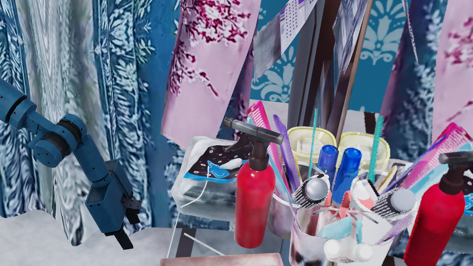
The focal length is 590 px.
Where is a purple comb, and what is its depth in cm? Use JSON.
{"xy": [291, 163], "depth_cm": 90.4}
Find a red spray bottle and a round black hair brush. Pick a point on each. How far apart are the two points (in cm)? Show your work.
Red spray bottle: pixel (247, 193), depth: about 84.6 cm
Round black hair brush: pixel (306, 194), depth: about 77.7 cm
Offset across the image: about 7.0 cm
Depth offset = 84.6 - 77.7 = 6.9 cm
Distance = sqrt(offset across the image^2 + depth offset^2) = sqrt(7.0^2 + 6.9^2) = 9.8 cm
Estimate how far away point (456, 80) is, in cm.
42.7
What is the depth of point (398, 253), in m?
0.525
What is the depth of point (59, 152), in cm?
109.2
